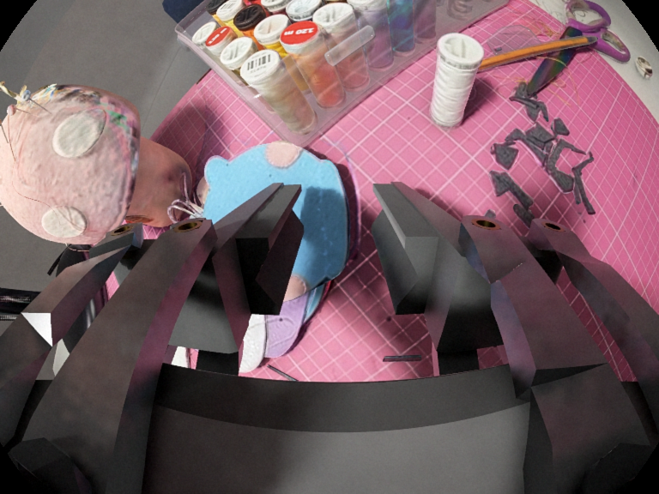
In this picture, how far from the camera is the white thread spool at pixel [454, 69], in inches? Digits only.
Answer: 3.2
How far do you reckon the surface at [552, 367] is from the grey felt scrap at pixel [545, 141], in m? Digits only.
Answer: 0.158
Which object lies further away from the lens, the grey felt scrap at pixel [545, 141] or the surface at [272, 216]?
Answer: grey felt scrap at pixel [545, 141]
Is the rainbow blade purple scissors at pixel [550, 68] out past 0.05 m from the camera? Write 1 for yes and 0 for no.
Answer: 1
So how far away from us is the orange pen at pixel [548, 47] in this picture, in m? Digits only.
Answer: 0.097
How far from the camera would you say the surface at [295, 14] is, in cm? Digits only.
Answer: 9.5
